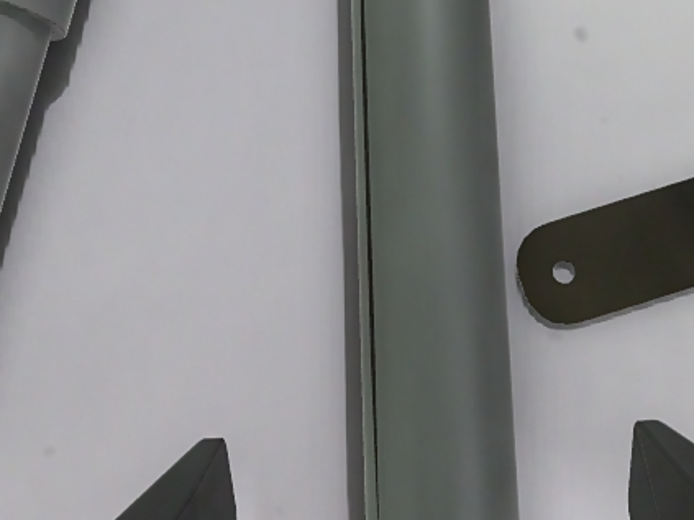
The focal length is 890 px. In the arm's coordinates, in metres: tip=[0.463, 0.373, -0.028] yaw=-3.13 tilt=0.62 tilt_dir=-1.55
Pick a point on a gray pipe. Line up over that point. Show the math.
Gray pipe: pixel (438, 437)
Spot straight below the gripper: (423, 438)
Offset right in the image ≈ 0.003 m
Offset up in the image ≈ 0.000 m
Image right, in the arm's axes = (cos(yaw), sin(yaw)) = (cos(-3.13), sin(-3.13)) = (-1.000, -0.012)
Image up, in the arm's axes = (-sin(yaw), cos(yaw)) = (0.012, -1.000)
Move = offset right × image right + offset up × image up = 0.003 × (-1.000, -0.012) + 0.000 × (0.012, -1.000) = (-0.003, 0.000) m
Goal = tip + move = (0.463, 0.373) + (-0.003, 0.000) = (0.460, 0.373) m
Distance to move = √((-0.003)² + 0.000²) = 0.003 m
Lined up already (within 0.02 m)? 0.003 < 0.02, so yes
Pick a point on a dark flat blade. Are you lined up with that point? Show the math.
Dark flat blade: pixel (619, 258)
Spot straight below the gripper: (423, 438)
Offset right in the image ≈ 0.041 m
Offset up in the image ≈ 0.032 m
Image right, in the arm's axes = (cos(yaw), sin(yaw)) = (cos(-3.13), sin(-3.13)) = (-1.000, -0.012)
Image up, in the arm's axes = (-sin(yaw), cos(yaw)) = (0.012, -1.000)
Move = offset right × image right + offset up × image up = 0.041 × (-1.000, -0.012) + 0.032 × (0.012, -1.000) = (-0.041, -0.032) m
Goal = tip + move = (0.463, 0.373) + (-0.041, -0.032) = (0.422, 0.341) m
Distance to move = √((-0.041)² + (-0.032)²) = 0.052 m
Lined up (within 0.02 m)? 0.052 ≥ 0.02, so no
